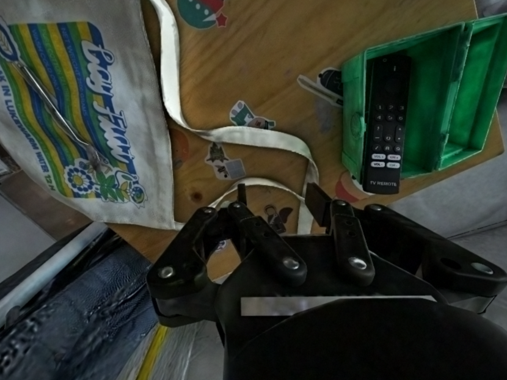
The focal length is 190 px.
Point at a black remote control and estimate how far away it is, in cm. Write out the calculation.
Location: (385, 140)
Edges: (379, 194), (393, 54)
Span in the image = sqrt((393 - 379)^2 + (194 - 54)^2) = 141 px
Actual span ≈ 15.4 cm
Depth = focal length * actual span / span in the image = 190 * 15.4 / 141 = 20.8 cm
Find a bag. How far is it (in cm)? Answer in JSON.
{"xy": [100, 43], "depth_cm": 23.6}
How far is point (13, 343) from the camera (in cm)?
30.0
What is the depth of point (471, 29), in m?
0.154
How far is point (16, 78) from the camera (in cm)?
26.4
